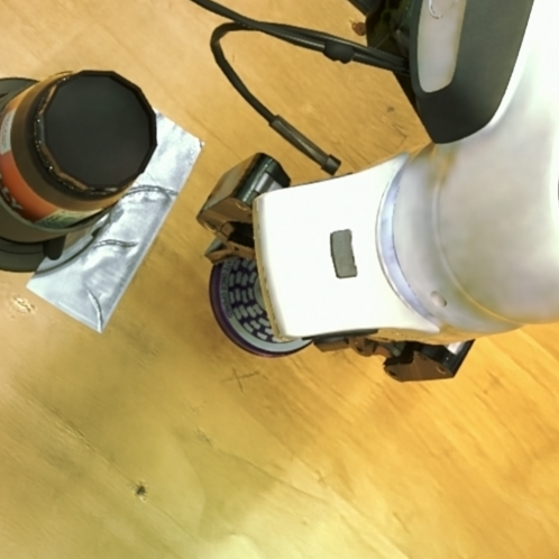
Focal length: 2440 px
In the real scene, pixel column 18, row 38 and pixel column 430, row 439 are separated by 0.33 metres, point to point.
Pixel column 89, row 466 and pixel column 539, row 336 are 0.29 metres apart.
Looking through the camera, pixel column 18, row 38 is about 1.33 metres away.
